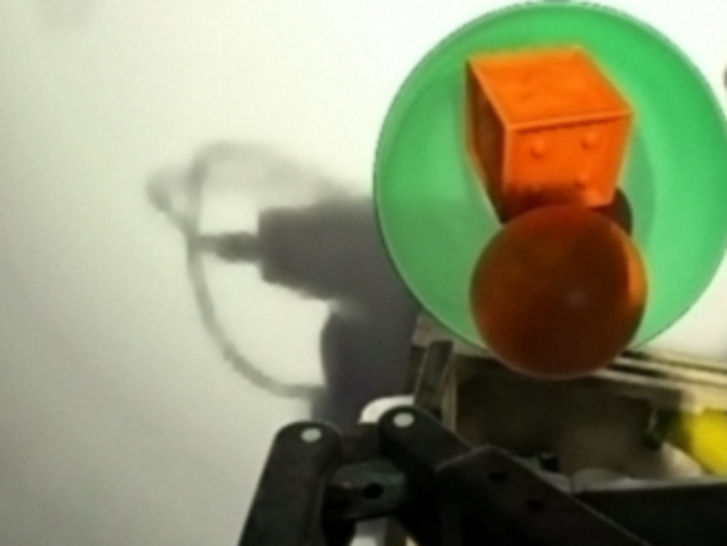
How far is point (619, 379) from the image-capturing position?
0.268 m

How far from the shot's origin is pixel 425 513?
0.379 ft

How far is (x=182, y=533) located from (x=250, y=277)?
25.4 centimetres

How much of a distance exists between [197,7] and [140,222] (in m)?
0.136

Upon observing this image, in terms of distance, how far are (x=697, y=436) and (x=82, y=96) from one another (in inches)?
16.98

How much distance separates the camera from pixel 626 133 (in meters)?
0.206

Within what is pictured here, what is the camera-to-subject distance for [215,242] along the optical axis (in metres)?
0.345

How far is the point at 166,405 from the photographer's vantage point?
39.6 cm

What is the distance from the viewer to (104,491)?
1.463ft

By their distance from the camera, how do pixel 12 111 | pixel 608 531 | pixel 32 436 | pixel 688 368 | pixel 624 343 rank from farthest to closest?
pixel 32 436
pixel 12 111
pixel 688 368
pixel 624 343
pixel 608 531

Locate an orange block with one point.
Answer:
[573, 118]

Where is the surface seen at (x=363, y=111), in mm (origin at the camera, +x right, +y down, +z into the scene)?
(-2, -87, 302)

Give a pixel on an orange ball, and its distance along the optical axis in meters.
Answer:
[533, 312], 0.193 meters

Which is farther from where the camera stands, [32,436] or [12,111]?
[32,436]

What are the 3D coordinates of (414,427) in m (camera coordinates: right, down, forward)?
(0.010, 0.031, 0.110)

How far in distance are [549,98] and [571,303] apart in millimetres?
84

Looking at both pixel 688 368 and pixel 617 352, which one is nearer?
pixel 617 352

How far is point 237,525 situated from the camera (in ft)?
1.394

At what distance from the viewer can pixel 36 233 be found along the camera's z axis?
37.1 centimetres
